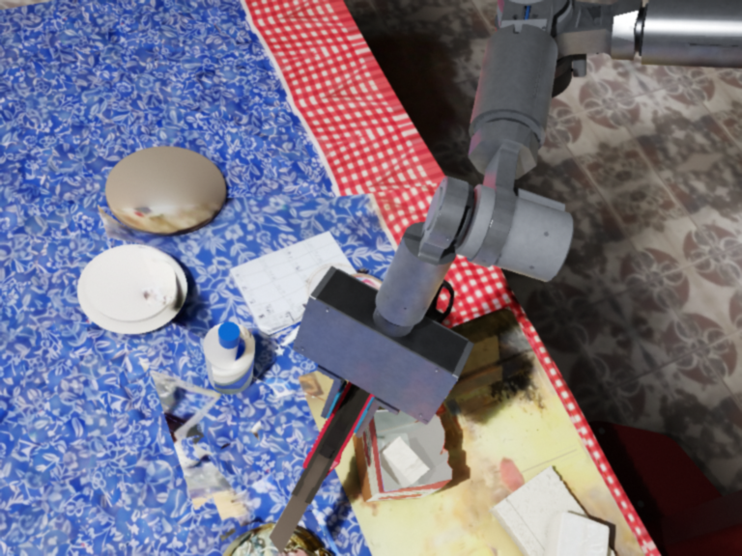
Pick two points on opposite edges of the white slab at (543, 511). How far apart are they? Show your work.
Actual size ≈ 9.2 cm
Edges: (511, 537), (569, 493)
Apparent size = √((569 - 511)² + (537 - 493)²) = 73 px
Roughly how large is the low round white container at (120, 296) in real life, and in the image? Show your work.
Actual size ≈ 13.8 cm
Edges: (77, 289), (187, 289)
Apparent size = 187 - 77 = 110 px
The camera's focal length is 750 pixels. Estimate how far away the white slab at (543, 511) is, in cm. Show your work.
Distance = focal length × actual size / apparent size = 750 × 9.2 / 73 = 94.5 cm
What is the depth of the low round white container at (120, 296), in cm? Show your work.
Distance = focal length × actual size / apparent size = 750 × 13.8 / 110 = 94.1 cm
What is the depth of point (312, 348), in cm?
68.2
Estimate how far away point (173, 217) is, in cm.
103.4
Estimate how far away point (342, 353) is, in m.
0.668
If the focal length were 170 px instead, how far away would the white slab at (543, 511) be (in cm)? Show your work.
Distance = focal length × actual size / apparent size = 170 × 9.2 / 73 = 21.4 cm
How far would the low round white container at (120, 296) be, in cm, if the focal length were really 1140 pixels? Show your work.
Distance = focal length × actual size / apparent size = 1140 × 13.8 / 110 = 143.0 cm
